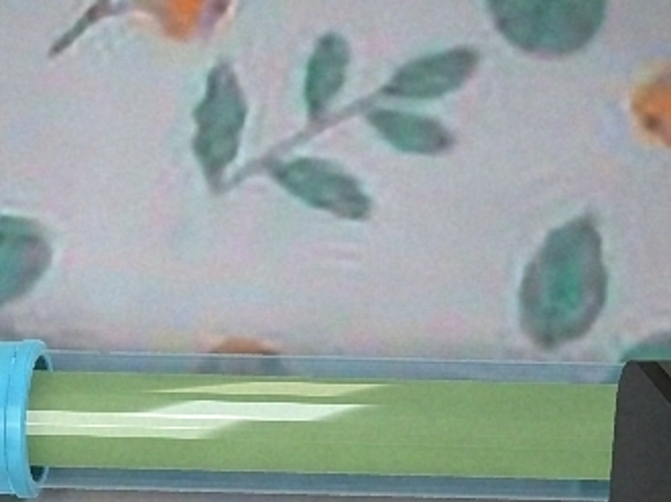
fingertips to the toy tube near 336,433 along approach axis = 15.0 centimeters
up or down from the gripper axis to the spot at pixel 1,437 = down
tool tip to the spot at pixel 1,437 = 16.7 centimeters
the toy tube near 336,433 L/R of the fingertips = right
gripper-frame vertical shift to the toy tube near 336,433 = down: 5.6 centimeters
